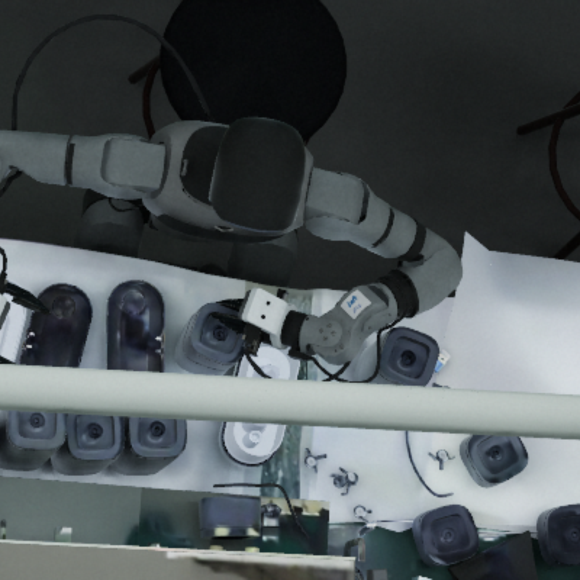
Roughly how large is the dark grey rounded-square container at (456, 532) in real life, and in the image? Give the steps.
Actual size ~ 8.8 cm
Edges: (416, 545), (475, 525)
Apparent size = sqrt((475 - 416)**2 + (545 - 525)**2) = 62 px
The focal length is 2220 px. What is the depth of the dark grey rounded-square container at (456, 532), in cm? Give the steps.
Depth = focal length * actual size / apparent size = 2220 * 8.8 / 62 = 315.1 cm
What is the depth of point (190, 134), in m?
2.872
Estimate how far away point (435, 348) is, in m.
3.029
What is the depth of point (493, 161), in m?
4.056
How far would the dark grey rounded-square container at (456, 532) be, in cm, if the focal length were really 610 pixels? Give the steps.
Depth = focal length * actual size / apparent size = 610 * 8.8 / 62 = 86.6 cm
